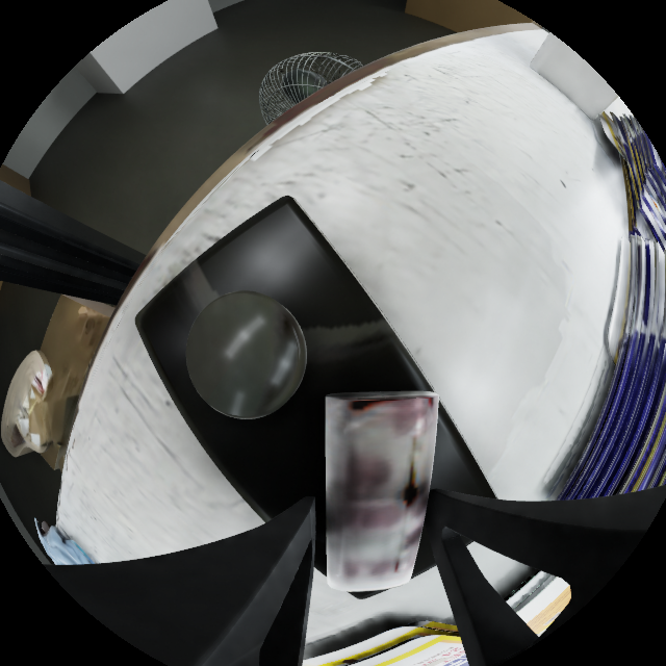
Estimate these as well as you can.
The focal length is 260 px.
gripper line-up move for the point at (314, 607) - left by 0.02 m, then down by 0.08 m
the point at (433, 364) lateral displacement from the jaws - right by 0.02 m
gripper move to the point at (389, 614) (L/R, U/D, F/B) - right by 0.02 m, then down by 0.09 m, then forward by 0.01 m
the point at (433, 364) forward separation from the jaw tips along the tool axis - 0.01 m
EE vertical move in image to aim at the point at (433, 364) - up
distance from camera to the point at (314, 607) - 0.08 m
